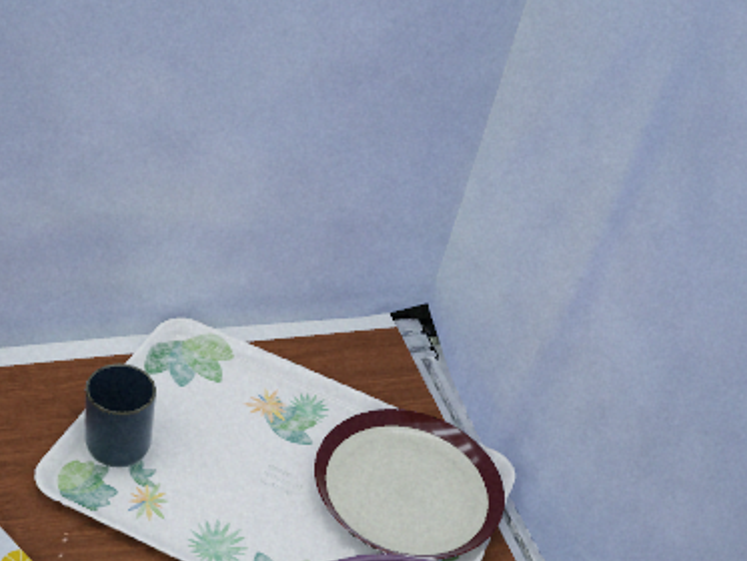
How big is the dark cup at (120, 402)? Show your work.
True span ≈ 10.6 cm
Edges: (120, 362), (120, 466)
Apparent span = 466 - 362 = 104 px
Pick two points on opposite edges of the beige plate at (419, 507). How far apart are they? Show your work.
True span ≈ 20.3 cm
Edges: (314, 468), (504, 498)
Apparent span = √((504 - 314)² + (498 - 468)²) = 192 px
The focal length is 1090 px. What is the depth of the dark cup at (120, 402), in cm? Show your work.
Distance from the camera = focal length × true span / apparent span = 1090 × 10.6 / 104 = 111.1 cm
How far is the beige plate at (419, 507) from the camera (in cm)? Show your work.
Distance from the camera = focal length × true span / apparent span = 1090 × 20.3 / 192 = 115.2 cm
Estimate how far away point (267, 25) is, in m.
1.033
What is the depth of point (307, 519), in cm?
111.8
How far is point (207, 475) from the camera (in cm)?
113.7
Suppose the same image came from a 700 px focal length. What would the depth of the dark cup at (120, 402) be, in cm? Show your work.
Distance from the camera = focal length × true span / apparent span = 700 × 10.6 / 104 = 71.3 cm
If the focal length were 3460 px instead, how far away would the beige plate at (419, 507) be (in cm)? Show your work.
Distance from the camera = focal length × true span / apparent span = 3460 × 20.3 / 192 = 365.8 cm
